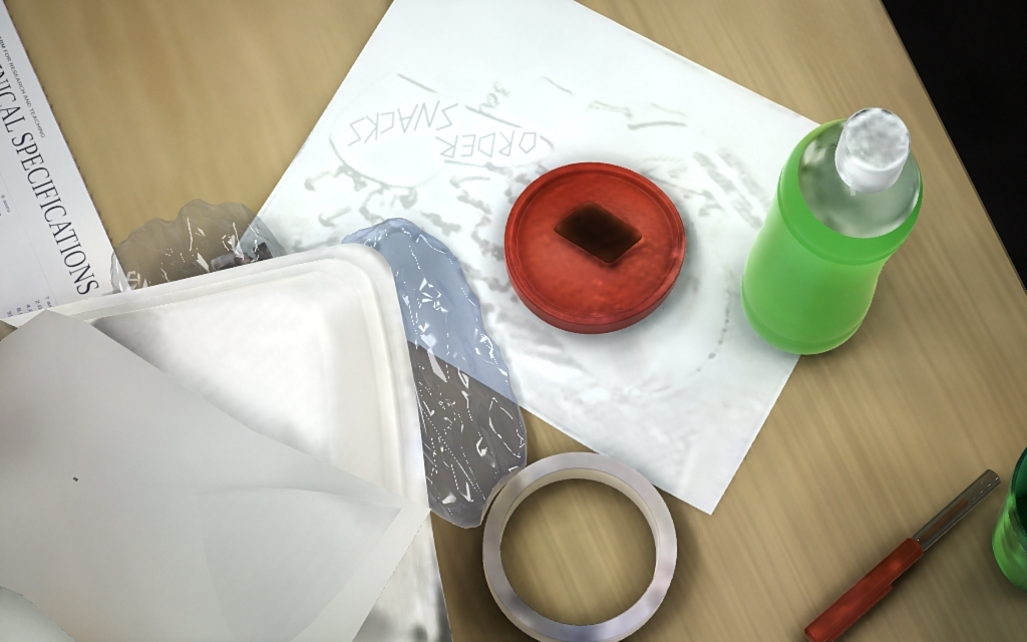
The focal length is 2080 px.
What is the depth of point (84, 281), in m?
1.062
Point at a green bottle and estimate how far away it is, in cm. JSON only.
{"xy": [852, 233], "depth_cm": 90.0}
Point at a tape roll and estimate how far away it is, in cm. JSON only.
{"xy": [621, 629], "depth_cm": 99.1}
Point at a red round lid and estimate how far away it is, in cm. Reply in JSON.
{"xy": [632, 239], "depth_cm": 106.3}
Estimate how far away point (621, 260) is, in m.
1.059
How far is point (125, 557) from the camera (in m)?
0.914
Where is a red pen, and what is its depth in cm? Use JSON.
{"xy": [957, 509], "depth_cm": 102.2}
